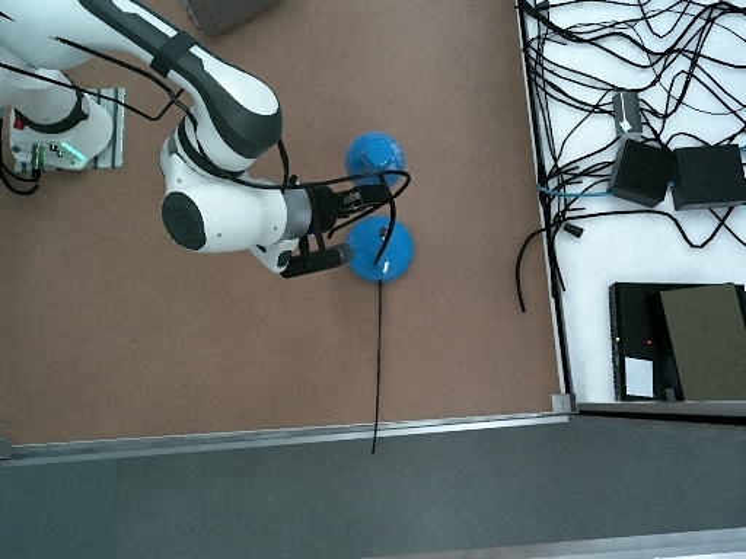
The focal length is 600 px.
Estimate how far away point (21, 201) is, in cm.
134.2
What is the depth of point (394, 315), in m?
1.281
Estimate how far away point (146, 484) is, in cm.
193.2
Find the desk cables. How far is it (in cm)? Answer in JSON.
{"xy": [545, 3], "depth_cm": 141.2}
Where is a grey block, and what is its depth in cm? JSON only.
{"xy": [631, 104], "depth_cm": 135.6}
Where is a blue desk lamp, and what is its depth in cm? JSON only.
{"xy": [376, 243], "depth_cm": 127.9}
